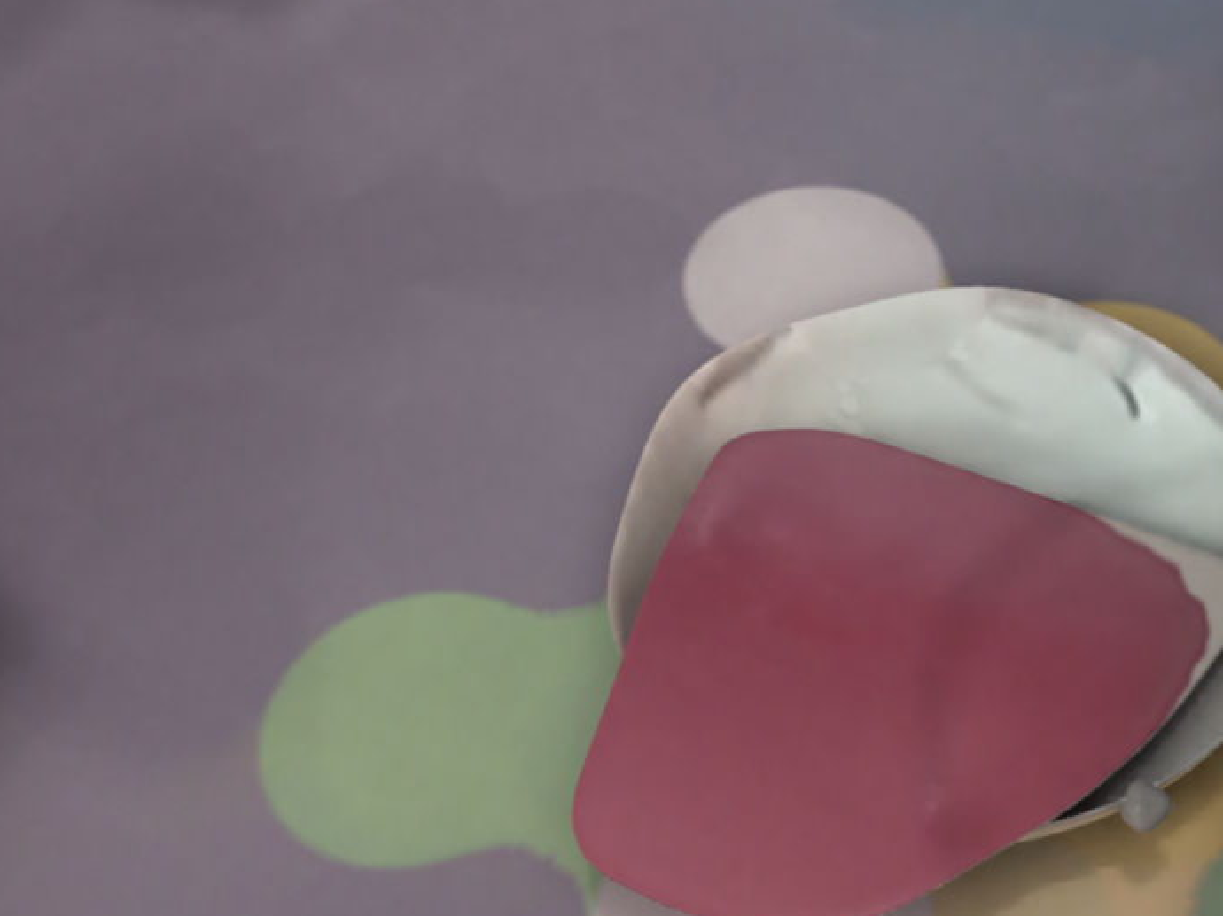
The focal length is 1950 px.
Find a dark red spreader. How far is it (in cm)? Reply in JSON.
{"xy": [786, 667], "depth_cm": 40.8}
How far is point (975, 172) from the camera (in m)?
0.55
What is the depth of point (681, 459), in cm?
46.0
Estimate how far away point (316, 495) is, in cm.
47.1
